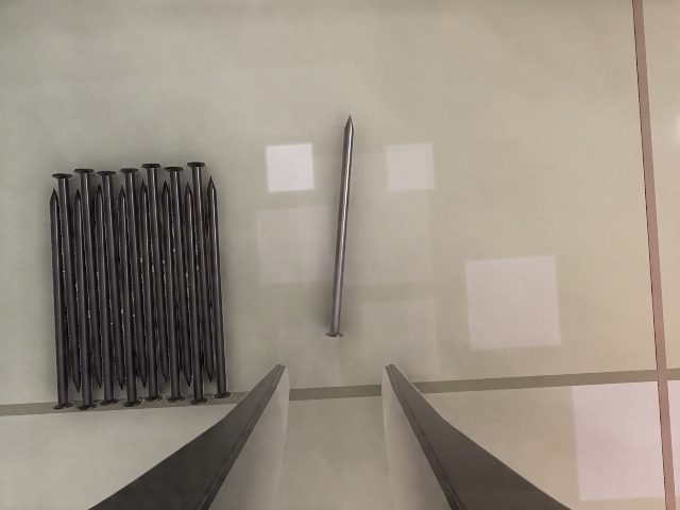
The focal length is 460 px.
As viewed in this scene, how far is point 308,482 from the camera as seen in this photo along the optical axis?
0.512 ft

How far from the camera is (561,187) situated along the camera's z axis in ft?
0.507

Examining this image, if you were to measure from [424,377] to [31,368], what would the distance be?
0.445ft

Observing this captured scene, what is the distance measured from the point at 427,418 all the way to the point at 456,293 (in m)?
0.079

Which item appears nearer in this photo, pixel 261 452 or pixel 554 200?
pixel 261 452

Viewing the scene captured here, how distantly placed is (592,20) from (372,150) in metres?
0.086

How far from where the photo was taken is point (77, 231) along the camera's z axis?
15.5cm

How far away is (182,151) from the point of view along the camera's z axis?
158 millimetres

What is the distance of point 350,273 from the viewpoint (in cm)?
15.6

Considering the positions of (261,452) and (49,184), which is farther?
(49,184)

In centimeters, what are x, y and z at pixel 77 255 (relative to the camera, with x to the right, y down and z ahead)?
(-8.9, 0.0, 15.5)

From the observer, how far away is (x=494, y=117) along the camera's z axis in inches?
6.11

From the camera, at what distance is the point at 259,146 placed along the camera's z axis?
15.7 centimetres

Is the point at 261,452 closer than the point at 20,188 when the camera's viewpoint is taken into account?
Yes

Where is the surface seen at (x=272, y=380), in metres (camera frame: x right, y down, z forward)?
(-0.015, 0.028, 0.102)

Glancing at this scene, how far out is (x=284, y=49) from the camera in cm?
15.7

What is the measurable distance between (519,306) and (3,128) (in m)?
0.188
